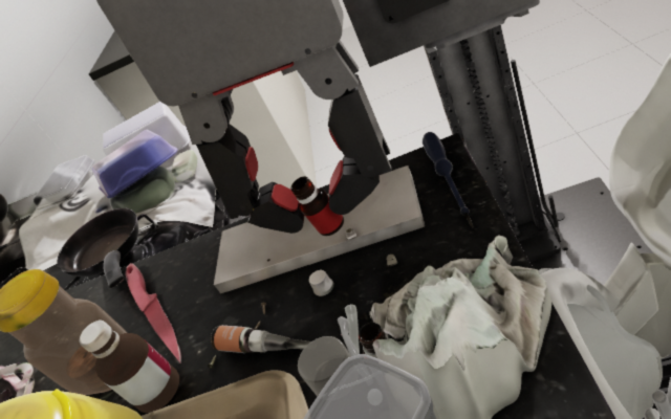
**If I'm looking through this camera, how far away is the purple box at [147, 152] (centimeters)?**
103.4 centimeters

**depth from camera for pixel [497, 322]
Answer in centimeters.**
46.3 centimeters

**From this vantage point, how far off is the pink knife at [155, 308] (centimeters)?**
69.7 centimeters

